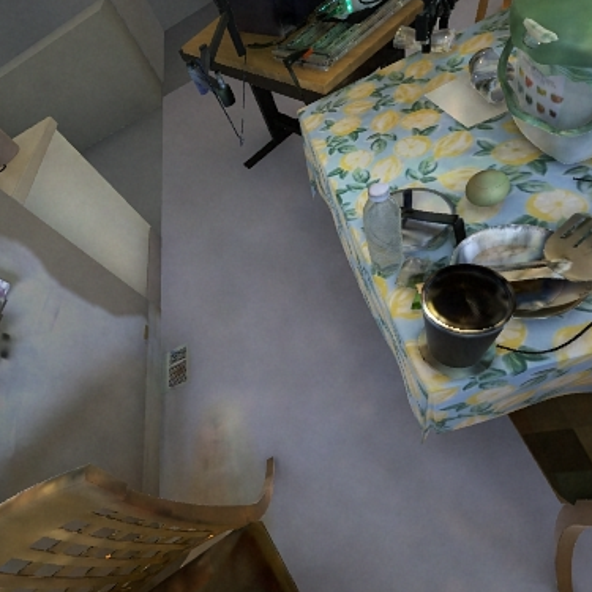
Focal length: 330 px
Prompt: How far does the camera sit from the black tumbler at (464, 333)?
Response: 0.40 m.

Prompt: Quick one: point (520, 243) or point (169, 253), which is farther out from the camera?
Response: Point (169, 253).

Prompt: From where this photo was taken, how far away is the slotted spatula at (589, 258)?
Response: 0.54 m.

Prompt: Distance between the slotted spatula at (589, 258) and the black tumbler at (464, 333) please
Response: 0.29 m.

